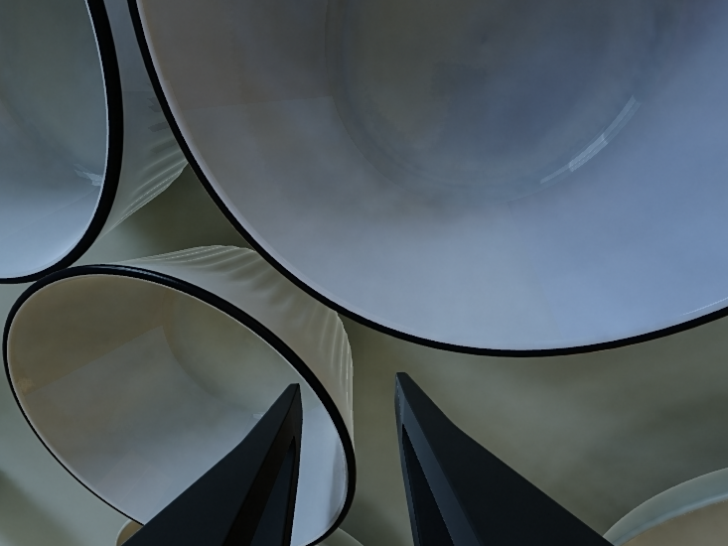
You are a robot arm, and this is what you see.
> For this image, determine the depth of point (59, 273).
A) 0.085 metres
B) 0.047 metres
A
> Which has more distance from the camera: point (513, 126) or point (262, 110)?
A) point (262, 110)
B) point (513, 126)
B
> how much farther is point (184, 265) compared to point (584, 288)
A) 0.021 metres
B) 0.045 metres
A
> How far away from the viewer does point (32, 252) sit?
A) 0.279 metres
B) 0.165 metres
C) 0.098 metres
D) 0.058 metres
C
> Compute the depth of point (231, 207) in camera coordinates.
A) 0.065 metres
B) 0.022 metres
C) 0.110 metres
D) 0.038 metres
A
